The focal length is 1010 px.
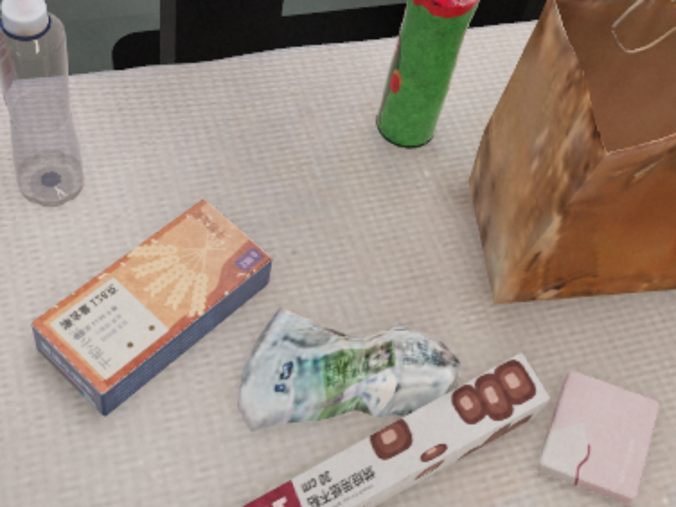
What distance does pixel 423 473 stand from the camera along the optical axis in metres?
0.854

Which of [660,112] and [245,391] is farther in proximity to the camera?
[660,112]

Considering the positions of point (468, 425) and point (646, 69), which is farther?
point (646, 69)

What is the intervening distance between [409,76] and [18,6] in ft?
1.236

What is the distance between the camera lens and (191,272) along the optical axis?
90.1cm

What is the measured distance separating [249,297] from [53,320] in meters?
0.180

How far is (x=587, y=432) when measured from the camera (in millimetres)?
902

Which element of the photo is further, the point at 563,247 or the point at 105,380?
the point at 563,247

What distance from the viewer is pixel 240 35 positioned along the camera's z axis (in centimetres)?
134.6

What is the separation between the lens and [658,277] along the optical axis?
3.274 feet

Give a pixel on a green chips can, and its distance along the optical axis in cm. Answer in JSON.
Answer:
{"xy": [432, 47], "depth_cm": 95.5}

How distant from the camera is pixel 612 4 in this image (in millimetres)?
878

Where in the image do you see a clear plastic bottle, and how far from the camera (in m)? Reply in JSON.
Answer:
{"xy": [40, 157], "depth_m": 0.911}

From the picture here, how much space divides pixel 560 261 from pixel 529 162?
9.9 centimetres

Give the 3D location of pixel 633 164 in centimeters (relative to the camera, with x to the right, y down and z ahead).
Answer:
(23.6, -7.1, 80.2)

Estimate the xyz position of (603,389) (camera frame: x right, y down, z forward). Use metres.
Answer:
(0.245, 0.125, 0.929)

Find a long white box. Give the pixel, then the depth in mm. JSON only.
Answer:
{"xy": [389, 466], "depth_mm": 836}

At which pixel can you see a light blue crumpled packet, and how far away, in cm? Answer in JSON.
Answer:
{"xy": [371, 369], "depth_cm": 88.1}

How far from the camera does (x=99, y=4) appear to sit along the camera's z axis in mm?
2148

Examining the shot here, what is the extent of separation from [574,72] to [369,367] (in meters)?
0.305

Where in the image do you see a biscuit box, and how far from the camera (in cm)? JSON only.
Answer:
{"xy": [133, 299], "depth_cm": 87.8}

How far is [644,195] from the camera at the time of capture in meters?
0.859
